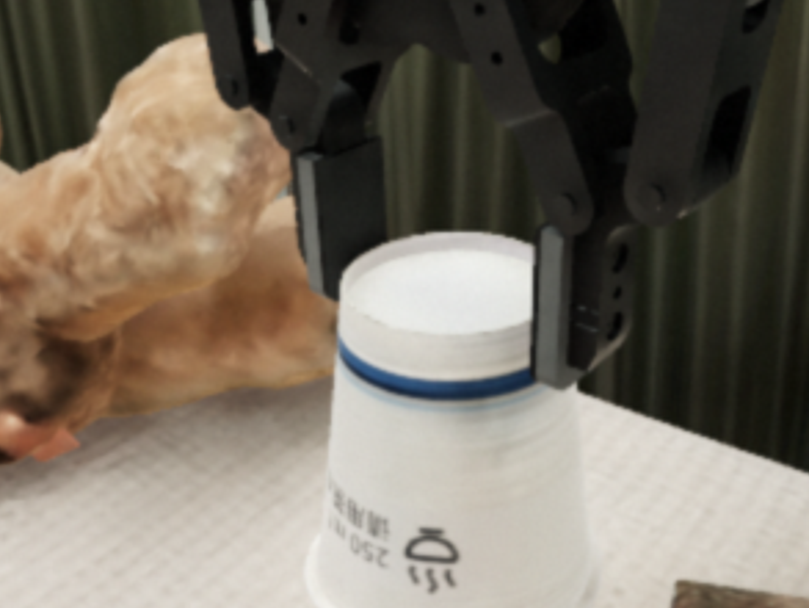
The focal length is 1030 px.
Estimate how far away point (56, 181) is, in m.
0.40
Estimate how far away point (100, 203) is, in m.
0.39
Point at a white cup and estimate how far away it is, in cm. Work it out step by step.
Location: (503, 540)
Edges: (329, 446), (582, 446)
Size in pixels = 582 - 329 = 253 px
Actual size ≈ 6.0 cm
Depth = focal length · actual size / size in pixels = 1030 · 6.0 / 253 = 24.4 cm
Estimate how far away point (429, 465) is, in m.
0.23
